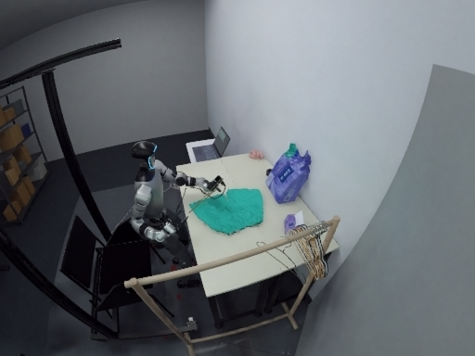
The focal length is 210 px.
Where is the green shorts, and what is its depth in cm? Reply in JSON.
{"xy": [232, 214], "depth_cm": 132.1}
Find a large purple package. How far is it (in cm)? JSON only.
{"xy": [288, 171], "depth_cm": 136.0}
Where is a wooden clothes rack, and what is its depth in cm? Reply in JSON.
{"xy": [139, 288], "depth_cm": 60.2}
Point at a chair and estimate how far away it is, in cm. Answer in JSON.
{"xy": [116, 255], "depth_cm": 137.3}
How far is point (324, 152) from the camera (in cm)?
113.2
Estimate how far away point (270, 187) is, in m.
1.48
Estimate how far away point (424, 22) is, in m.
0.38
